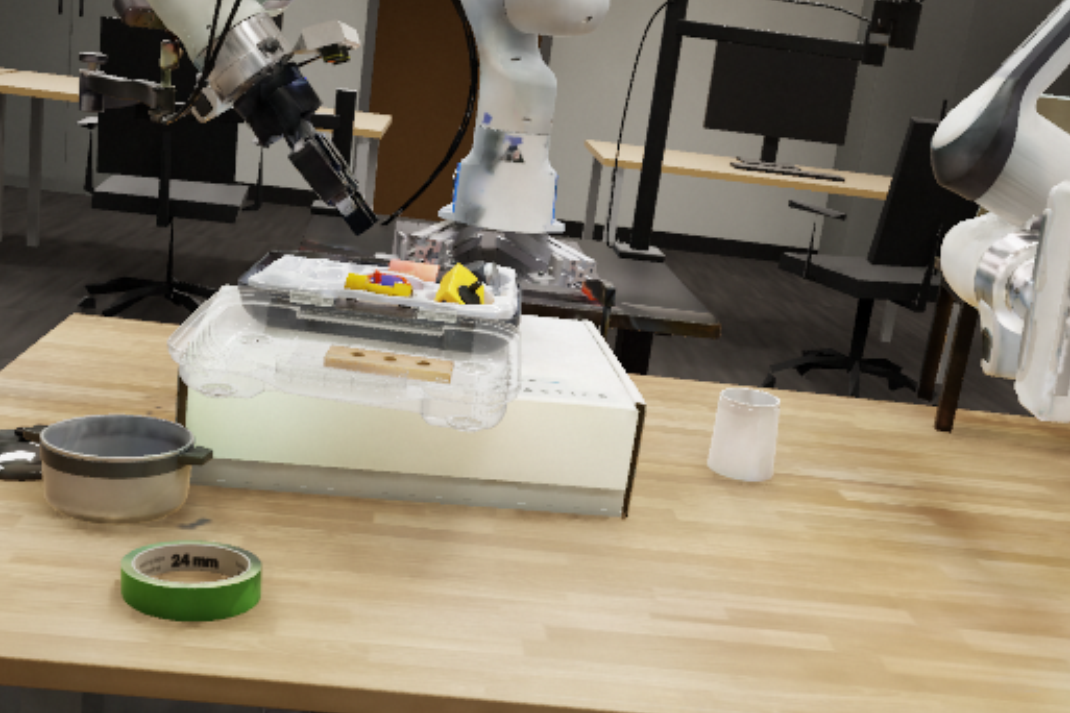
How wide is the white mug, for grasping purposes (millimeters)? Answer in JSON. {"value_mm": 66}
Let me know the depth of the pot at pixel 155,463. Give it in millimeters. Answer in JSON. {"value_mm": 1059}
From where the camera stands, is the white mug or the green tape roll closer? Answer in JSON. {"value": "green tape roll"}
